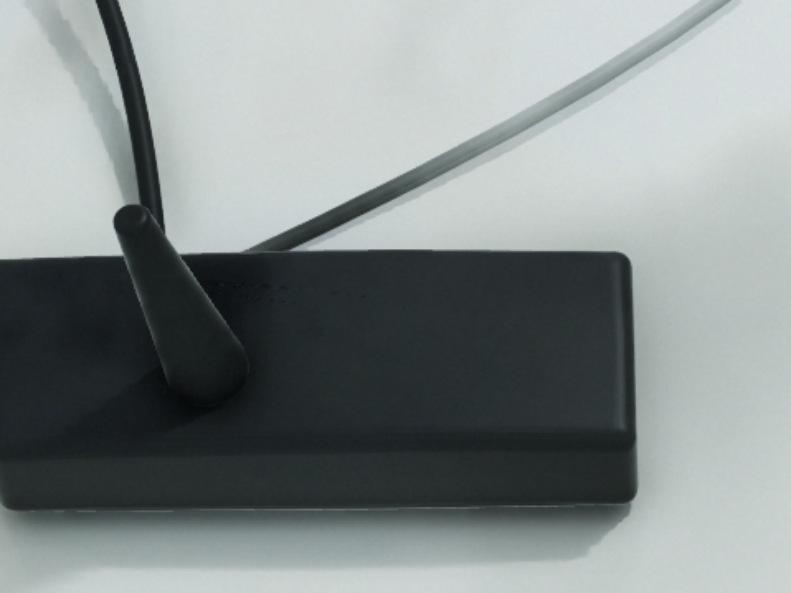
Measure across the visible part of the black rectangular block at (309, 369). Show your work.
True span ≈ 6.0 cm
Endpoints: (309, 251), (310, 510)
Apparent span = √((310 − 309)² + (510 − 251)²) = 259 px
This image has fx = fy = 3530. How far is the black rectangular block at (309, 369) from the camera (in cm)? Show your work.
Distance from the camera = focal length × true span / apparent span = 3530 × 6.0 / 259 = 81.8 cm
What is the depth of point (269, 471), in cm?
80.6
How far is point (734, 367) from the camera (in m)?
0.84
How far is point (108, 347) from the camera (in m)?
0.81
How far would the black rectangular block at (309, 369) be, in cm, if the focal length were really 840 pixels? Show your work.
Distance from the camera = focal length × true span / apparent span = 840 × 6.0 / 259 = 19.5 cm
